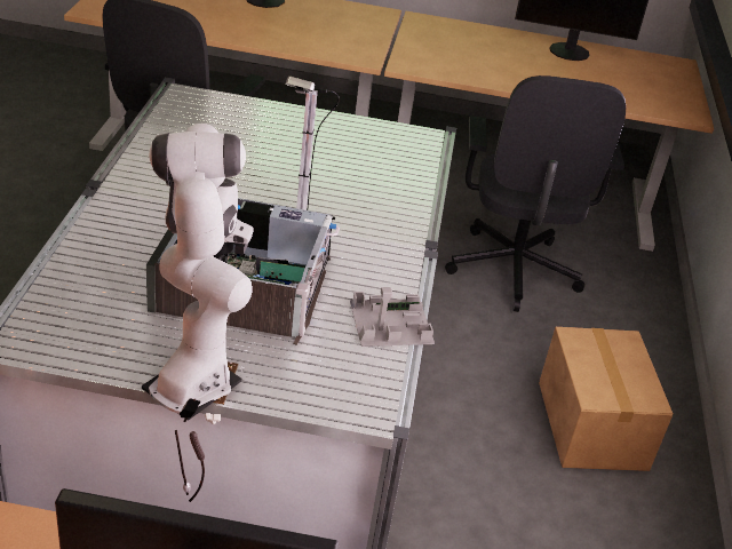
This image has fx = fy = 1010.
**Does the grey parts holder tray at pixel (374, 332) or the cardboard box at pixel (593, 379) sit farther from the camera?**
the cardboard box

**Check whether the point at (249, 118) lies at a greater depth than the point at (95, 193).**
yes

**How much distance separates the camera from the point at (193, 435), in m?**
2.40 m

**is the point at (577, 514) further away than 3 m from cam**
yes

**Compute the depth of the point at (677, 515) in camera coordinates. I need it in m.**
3.61 m

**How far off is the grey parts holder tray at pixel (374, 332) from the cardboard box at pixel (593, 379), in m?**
1.15 m

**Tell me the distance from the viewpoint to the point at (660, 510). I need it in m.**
3.61 m

